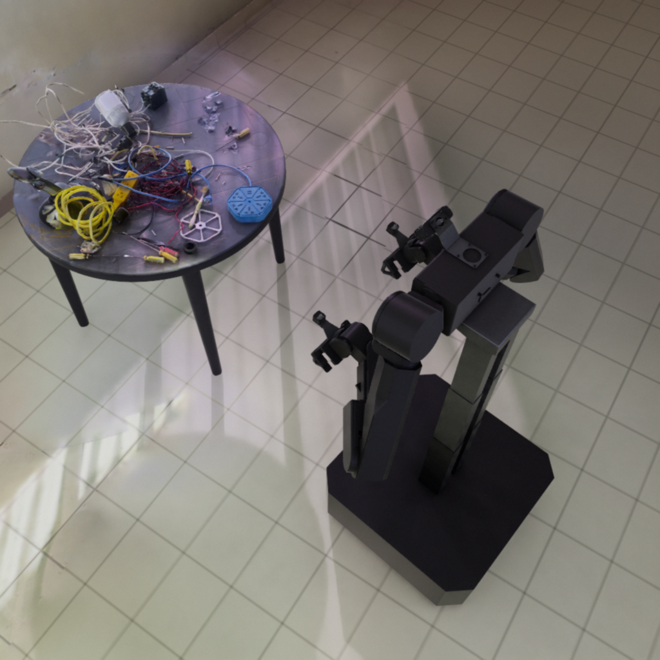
Estimate the distance between the camera and the spot at pixel (504, 267). No need to be exact. Write numbers in words. one hundred fifty-three centimetres
Along the viewing direction, how far away is the yellow extension cord coil @ (90, 227)? No need to be exact. Write numbers in words. two hundred eleven centimetres
Could you estimate how far the spot at pixel (69, 138) is from the camera? No need to be exact. Write numbers in words. two hundred forty-seven centimetres
what depth is the blue cord @ (170, 158) at
No need to be exact. Write numbers in words. two hundred thirty-eight centimetres
From the camera, how far is the spot at pixel (53, 169)? No need to be exact. Write numbers in words. two hundred forty-one centimetres
